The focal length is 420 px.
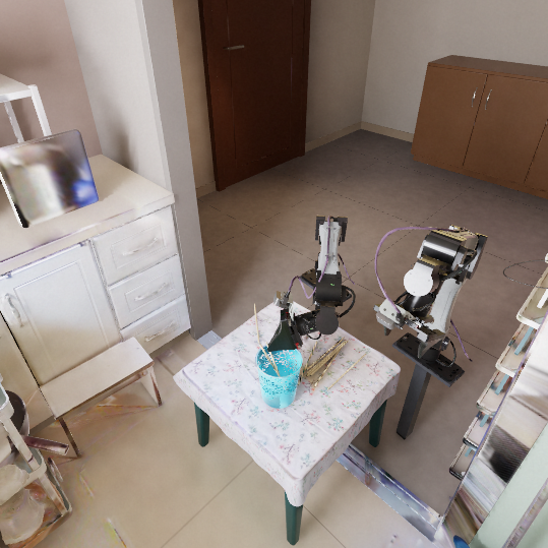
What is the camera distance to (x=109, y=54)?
1419 mm

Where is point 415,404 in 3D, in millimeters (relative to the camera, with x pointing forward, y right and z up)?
(1480, 484, -446)

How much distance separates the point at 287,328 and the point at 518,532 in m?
0.641

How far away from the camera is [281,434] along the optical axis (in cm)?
116.7

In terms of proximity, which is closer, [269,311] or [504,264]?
[269,311]

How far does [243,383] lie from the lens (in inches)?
51.22

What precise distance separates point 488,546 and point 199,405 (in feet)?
2.915

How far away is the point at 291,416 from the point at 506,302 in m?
1.559

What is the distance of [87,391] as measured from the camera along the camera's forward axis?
4.801 ft

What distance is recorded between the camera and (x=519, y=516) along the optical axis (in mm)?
1056

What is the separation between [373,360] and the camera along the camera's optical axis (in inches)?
53.80

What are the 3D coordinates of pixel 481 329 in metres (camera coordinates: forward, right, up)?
(2.069, 0.998, -0.268)

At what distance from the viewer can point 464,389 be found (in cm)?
179.6

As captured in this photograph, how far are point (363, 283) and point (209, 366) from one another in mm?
1247

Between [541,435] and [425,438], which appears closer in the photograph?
[541,435]

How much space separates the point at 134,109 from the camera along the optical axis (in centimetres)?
146.3

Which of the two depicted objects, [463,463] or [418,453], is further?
[418,453]
